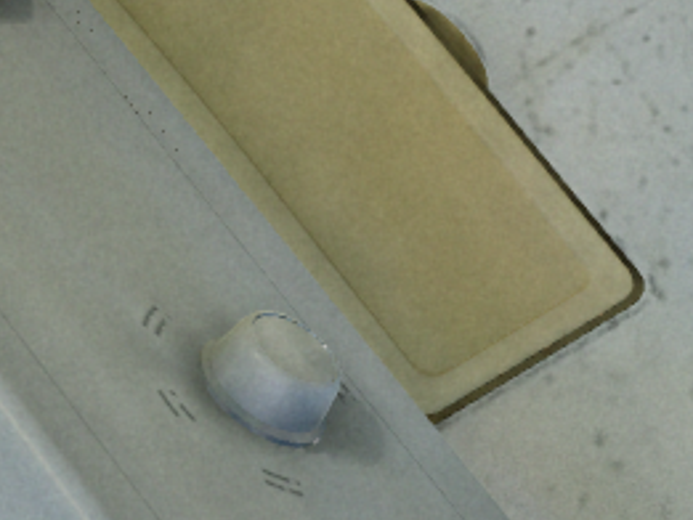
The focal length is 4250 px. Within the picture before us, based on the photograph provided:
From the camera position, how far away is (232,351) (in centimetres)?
120.2

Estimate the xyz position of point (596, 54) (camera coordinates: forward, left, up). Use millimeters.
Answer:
(1398, -82, 68)

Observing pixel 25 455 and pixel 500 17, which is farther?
pixel 500 17

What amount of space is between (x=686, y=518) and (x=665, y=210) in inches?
4.39

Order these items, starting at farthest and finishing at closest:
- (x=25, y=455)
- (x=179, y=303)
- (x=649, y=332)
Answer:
(x=649, y=332), (x=179, y=303), (x=25, y=455)

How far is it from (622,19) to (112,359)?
0.288 m

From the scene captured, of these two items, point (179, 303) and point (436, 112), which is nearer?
point (179, 303)

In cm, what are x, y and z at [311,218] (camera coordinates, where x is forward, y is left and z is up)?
(136.2, 1.1, 1.3)

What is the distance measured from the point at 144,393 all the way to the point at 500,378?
18.4cm

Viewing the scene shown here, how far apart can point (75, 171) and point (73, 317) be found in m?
0.075

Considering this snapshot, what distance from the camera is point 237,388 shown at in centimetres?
119.8

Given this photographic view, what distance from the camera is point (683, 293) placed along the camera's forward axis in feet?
4.439

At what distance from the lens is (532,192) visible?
4.487 ft

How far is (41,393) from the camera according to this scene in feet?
3.785

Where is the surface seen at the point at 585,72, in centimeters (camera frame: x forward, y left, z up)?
(139.4, -7.8, 6.1)

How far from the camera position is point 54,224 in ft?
4.018

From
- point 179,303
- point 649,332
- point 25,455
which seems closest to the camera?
point 25,455

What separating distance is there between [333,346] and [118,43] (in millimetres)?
133

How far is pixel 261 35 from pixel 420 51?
53 mm

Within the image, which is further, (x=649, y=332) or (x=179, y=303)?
(x=649, y=332)

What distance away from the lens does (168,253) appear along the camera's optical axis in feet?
4.098

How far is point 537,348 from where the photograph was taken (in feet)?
4.393

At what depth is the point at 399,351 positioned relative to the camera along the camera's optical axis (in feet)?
4.385
